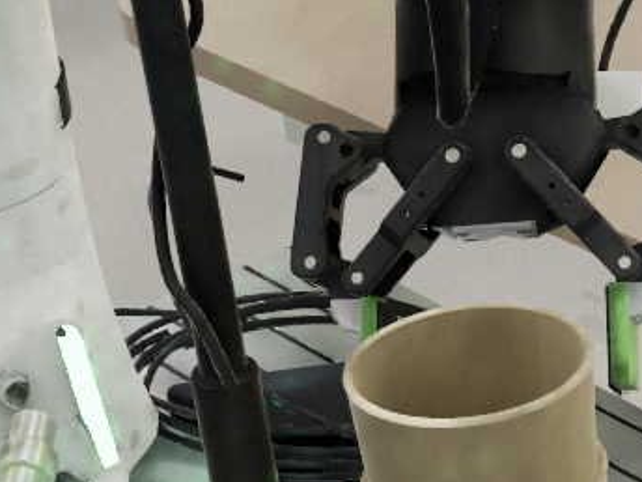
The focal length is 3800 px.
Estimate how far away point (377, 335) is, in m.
1.36
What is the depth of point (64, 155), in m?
1.70
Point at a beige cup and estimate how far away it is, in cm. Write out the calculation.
Location: (480, 400)
Opposite edges: (353, 420), (595, 414)
Size in pixels = sqrt((595 - 353)^2 + (420 - 414)^2) = 242 px
Real size: about 8.4 cm
Depth = focal length * real size / size in pixels = 3800 * 8.4 / 242 = 131.9 cm
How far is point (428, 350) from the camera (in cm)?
137.2
